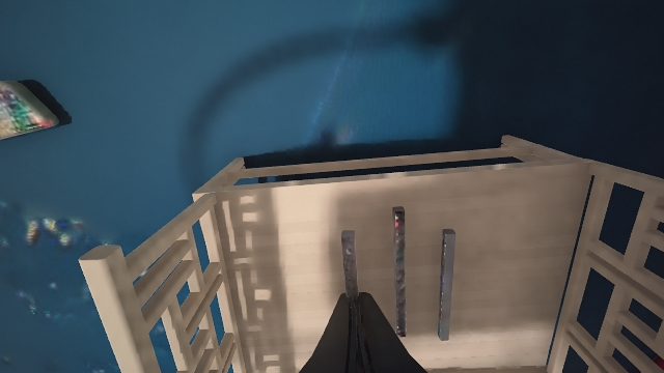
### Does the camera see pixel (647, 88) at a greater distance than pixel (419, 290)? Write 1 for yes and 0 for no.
1

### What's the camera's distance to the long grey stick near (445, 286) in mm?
107

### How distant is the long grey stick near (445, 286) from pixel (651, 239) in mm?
58

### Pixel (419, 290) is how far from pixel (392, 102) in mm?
85

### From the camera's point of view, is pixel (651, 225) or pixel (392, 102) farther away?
pixel (392, 102)

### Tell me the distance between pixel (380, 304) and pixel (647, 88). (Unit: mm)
160

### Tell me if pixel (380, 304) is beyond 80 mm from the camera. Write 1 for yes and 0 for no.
1

